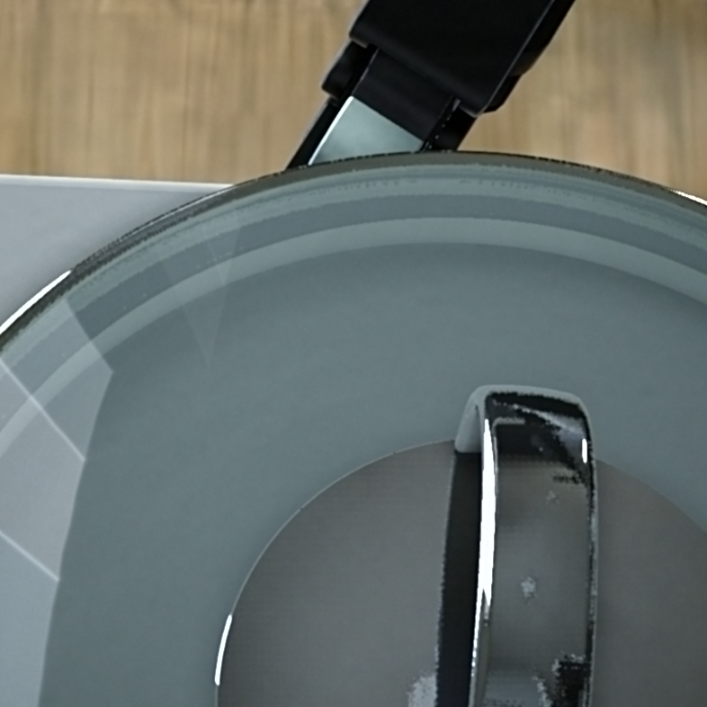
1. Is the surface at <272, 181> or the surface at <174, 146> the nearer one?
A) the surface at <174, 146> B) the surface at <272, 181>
B)
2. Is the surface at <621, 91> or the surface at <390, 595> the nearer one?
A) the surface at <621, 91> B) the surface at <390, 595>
B)
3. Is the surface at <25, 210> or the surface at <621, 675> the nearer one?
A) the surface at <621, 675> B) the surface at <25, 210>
A)
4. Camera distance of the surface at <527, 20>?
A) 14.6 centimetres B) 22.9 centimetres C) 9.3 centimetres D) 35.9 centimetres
D)
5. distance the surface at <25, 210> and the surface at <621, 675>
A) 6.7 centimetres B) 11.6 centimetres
B)
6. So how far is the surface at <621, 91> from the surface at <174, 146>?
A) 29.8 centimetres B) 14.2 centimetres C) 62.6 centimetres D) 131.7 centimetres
A)
